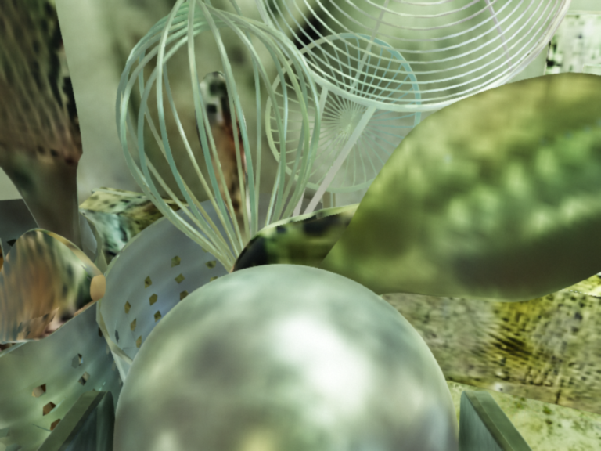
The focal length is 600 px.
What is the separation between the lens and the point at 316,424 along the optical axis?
0.119 m

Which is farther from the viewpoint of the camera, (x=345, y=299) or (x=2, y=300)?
(x=2, y=300)

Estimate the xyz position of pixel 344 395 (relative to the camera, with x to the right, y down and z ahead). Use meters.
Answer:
(0.009, 0.035, 0.123)

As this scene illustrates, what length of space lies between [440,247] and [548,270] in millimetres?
32

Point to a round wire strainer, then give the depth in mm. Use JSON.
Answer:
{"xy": [348, 123], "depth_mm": 284}

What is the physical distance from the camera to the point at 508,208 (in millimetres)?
160

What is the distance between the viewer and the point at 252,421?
118 millimetres

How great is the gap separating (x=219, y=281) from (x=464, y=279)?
2.69 inches

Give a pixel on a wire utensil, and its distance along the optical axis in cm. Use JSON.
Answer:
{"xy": [340, 157], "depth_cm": 25.5}

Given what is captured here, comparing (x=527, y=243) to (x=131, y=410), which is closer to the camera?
(x=131, y=410)

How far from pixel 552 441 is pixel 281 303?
0.318 m

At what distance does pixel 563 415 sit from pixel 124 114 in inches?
13.51

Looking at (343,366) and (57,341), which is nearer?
(343,366)

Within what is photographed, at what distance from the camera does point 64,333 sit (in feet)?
0.813

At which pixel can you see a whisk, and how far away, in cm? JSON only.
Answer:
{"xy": [203, 23], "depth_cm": 19.9}

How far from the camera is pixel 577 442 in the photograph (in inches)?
14.94

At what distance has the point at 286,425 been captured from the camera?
118 mm

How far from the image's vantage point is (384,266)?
18.8cm

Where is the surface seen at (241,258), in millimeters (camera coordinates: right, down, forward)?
(-21, 12, 219)

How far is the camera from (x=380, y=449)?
0.121 meters
